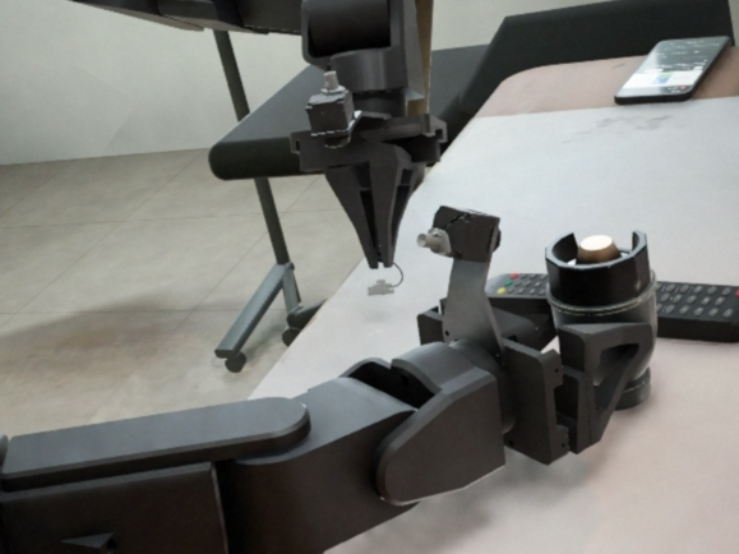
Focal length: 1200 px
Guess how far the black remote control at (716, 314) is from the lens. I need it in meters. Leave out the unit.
0.764

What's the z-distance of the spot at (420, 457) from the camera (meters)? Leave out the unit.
0.599

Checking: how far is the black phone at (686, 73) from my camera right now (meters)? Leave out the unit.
1.196

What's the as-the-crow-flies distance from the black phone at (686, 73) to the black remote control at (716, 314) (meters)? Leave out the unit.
0.492

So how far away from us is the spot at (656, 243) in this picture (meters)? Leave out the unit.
0.909

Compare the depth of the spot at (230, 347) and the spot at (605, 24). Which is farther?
spot at (230, 347)

